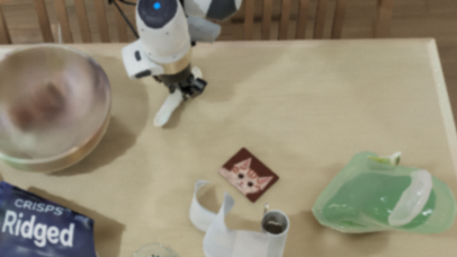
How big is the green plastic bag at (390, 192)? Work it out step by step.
Physical size ≈ 23.5 cm
Edge pixels: (323, 191), (452, 193)
Size in the image = √((452 − 323)² + (193 − 191)²) = 129 px
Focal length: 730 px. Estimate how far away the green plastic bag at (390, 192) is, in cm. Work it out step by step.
Depth = focal length × physical size / size in the image = 730 × 23.5 / 129 = 133.0 cm
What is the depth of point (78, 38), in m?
2.61
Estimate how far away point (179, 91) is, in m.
1.56
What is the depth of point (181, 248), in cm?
139.8
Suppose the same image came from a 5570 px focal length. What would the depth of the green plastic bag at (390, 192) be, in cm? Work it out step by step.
Depth = focal length × physical size / size in the image = 5570 × 23.5 / 129 = 1014.7 cm
